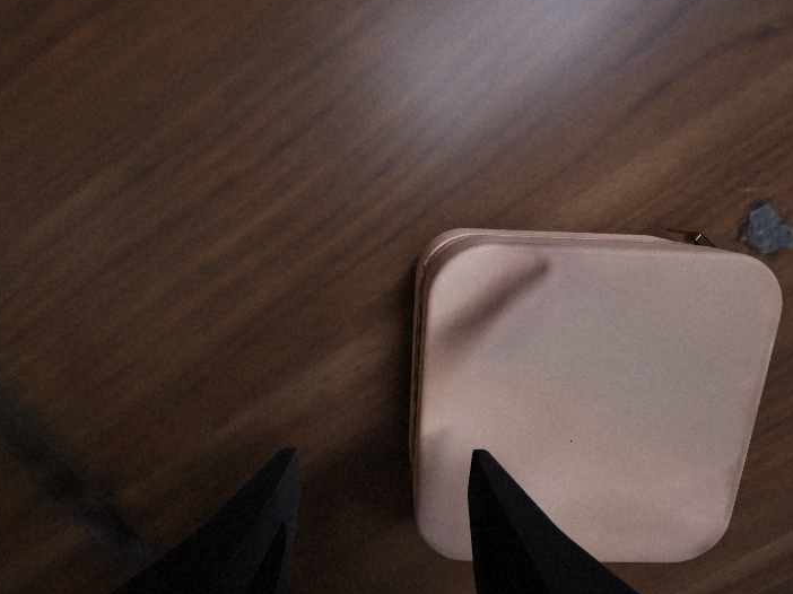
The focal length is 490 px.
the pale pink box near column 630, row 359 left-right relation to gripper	right
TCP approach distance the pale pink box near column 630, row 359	2.9 centimetres
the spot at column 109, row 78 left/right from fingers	8.7 centimetres to the left
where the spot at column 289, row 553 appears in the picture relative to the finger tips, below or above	below
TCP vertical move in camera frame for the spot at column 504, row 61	up
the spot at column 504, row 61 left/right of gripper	right
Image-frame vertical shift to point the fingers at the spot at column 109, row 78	up
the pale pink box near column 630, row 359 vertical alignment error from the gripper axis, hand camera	0.8 centimetres up
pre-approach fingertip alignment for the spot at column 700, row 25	10.2 centimetres to the right, 9.1 centimetres up
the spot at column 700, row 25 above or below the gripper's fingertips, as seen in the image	above
